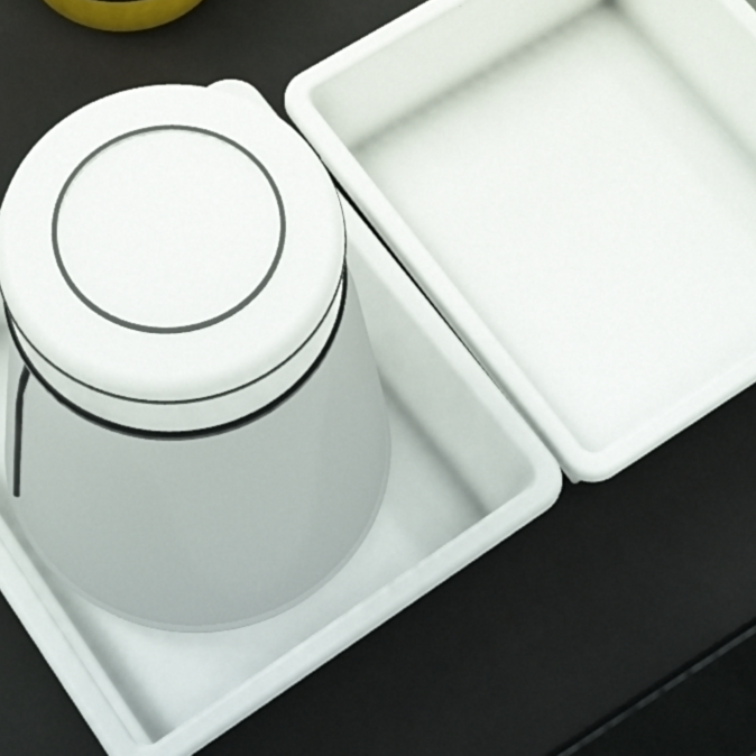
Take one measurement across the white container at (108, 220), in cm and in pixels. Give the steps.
Real size ≈ 9.9 cm
Opposite edges: (171, 85), (171, 440)
Size in pixels = 440 - 85 = 355 px
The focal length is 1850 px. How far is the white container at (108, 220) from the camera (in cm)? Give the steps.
Depth = focal length * real size / size in pixels = 1850 * 9.9 / 355 = 51.6 cm
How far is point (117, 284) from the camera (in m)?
0.490
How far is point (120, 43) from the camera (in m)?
0.726
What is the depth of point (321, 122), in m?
0.653
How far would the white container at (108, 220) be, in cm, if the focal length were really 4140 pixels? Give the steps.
Depth = focal length * real size / size in pixels = 4140 * 9.9 / 355 = 115.5 cm
